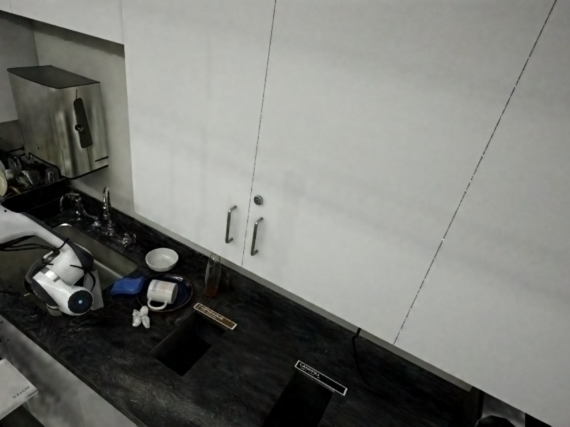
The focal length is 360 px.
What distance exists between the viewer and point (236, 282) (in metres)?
1.52

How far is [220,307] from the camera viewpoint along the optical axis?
4.815 feet

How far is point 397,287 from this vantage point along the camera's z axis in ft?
2.59

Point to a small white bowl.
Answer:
[156, 261]

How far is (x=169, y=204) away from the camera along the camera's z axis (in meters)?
1.05

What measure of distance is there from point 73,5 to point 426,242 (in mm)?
1045

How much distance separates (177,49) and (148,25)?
95 mm

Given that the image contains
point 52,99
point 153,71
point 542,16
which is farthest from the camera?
point 52,99

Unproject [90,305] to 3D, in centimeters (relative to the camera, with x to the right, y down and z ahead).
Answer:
(-58.6, 27.7, 107.9)

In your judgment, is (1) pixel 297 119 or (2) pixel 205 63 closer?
(1) pixel 297 119

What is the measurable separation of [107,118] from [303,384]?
4.382 ft

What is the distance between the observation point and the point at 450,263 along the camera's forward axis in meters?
0.71

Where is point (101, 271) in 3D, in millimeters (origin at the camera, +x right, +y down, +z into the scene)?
(-880, 278, 1723)

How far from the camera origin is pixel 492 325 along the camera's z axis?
0.72 meters

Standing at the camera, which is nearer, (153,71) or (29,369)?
(153,71)

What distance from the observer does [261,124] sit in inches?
31.24

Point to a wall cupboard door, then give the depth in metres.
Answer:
[186,125], 0.899 metres

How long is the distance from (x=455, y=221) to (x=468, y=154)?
0.412 ft

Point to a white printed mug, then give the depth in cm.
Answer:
(161,289), 138.7 cm

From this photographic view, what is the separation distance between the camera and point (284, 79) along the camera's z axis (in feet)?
2.39
